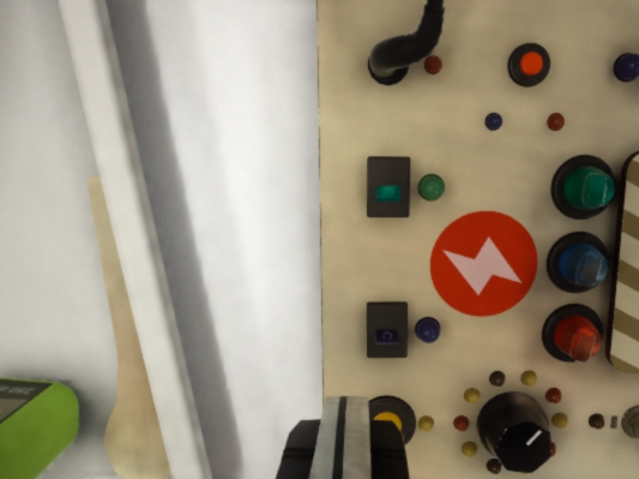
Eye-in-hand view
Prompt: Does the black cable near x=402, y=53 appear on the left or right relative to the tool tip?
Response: right

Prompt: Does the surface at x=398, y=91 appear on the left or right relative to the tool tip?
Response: right

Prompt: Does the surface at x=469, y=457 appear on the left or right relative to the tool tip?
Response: right

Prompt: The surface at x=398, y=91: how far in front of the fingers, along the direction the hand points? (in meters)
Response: 0.075 meters

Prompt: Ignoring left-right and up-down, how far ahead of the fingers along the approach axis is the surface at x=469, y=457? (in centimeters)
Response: 7.5 centimeters

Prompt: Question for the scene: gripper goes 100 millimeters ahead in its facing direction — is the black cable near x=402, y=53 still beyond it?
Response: no

